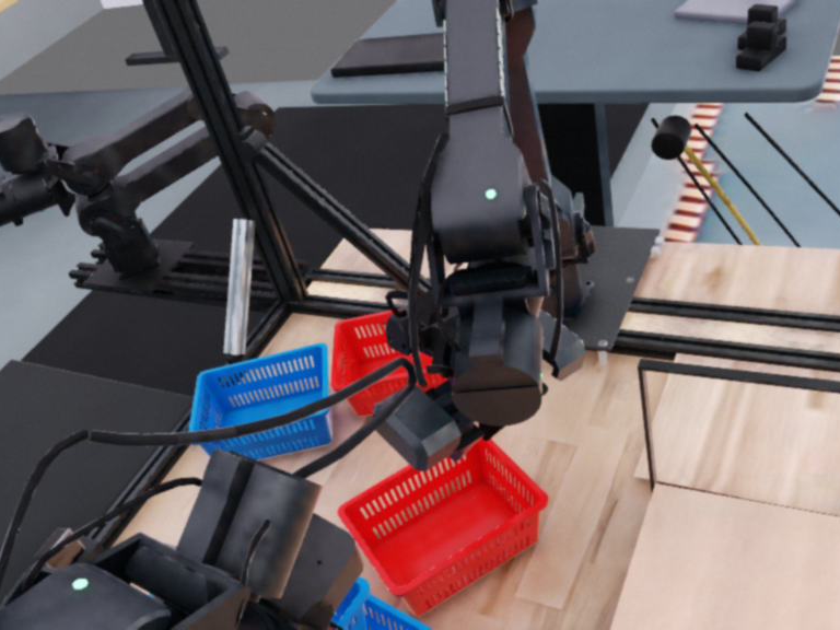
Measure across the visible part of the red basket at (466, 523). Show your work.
Physical size ≈ 15.6 cm
Edge pixels: (371, 566), (522, 470)
Size in the image = √((522 − 371)² + (566 − 470)²) = 179 px
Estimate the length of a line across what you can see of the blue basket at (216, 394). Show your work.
Physical size ≈ 15.6 cm
Edge pixels: (192, 404), (328, 372)
Size in the image = √((328 − 192)² + (404 − 372)²) = 140 px
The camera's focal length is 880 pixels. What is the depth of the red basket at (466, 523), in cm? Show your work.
Distance from the camera = focal length × physical size ÷ size in the image = 880 × 15.6 ÷ 179 = 76.7 cm
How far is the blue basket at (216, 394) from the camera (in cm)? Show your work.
Distance from the camera = focal length × physical size ÷ size in the image = 880 × 15.6 ÷ 140 = 98.1 cm
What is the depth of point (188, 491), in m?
0.962
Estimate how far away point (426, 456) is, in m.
0.644
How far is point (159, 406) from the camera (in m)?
1.074
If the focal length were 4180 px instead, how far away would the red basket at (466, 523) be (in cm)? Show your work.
Distance from the camera = focal length × physical size ÷ size in the image = 4180 × 15.6 ÷ 179 = 364.3 cm
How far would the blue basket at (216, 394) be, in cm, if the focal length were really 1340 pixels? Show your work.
Distance from the camera = focal length × physical size ÷ size in the image = 1340 × 15.6 ÷ 140 = 149.3 cm
